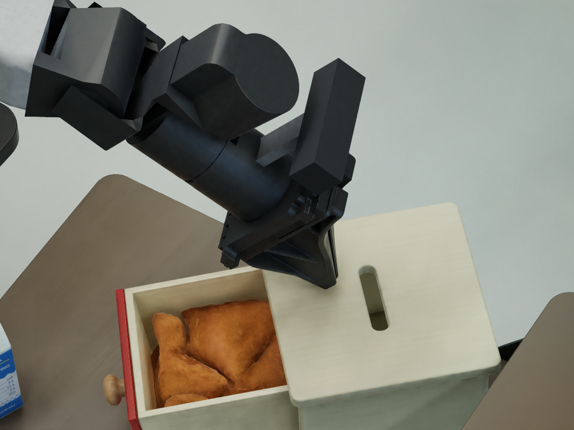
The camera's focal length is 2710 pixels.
- Is the point at (x=304, y=85) or the point at (x=279, y=179) the nearer one?
A) the point at (x=279, y=179)
B) the point at (x=304, y=85)
- A
- The point at (x=99, y=201) is how far from the camera?
A) 2.13 m
B) 1.00 m
C) 0.22 m
D) 0.47 m
- A
- If I'm looking through this camera, how far away is the point at (x=506, y=288)?
A) 2.93 m
B) 2.06 m
- A
- Need the farther of the point at (x=75, y=220) and the point at (x=267, y=123) from the camera.
A) the point at (x=267, y=123)
B) the point at (x=75, y=220)
- A
- Roughly how far is the point at (x=133, y=144) from the point at (x=99, y=201) in the actual scene?
A) 0.18 m
B) 0.33 m
C) 0.60 m
- B
- Can you tell how far the point at (x=133, y=144) is from the camera?
A) 1.80 m
B) 3.79 m
- A
- If you stretched a string from the point at (x=267, y=123) straight to the point at (x=75, y=220), how long would it be?
A) 0.98 m
B) 0.45 m
- A
